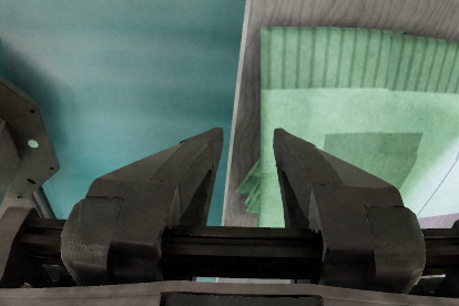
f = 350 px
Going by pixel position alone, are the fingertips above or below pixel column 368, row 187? above
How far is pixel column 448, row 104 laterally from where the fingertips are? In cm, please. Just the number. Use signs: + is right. 11.9
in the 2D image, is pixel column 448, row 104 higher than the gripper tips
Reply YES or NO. YES
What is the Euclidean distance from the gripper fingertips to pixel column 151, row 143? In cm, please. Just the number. 21.6
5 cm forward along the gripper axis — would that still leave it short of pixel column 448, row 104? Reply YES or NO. NO
